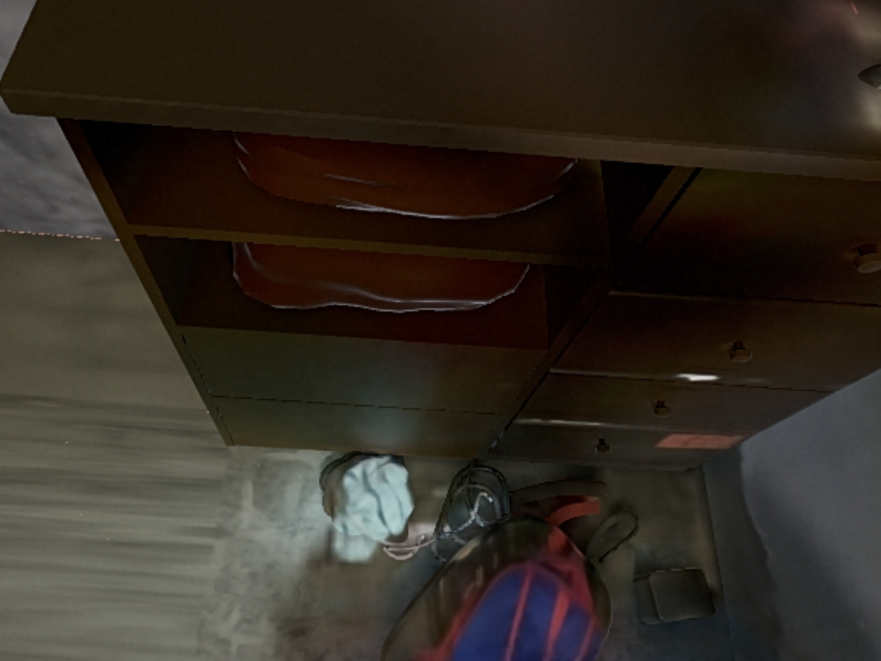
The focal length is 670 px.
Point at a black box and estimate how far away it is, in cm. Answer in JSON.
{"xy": [656, 592], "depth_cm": 123.4}
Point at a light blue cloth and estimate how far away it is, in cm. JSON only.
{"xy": [387, 499], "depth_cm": 130.7}
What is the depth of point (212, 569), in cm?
128.2
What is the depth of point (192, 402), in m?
1.43
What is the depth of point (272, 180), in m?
0.68
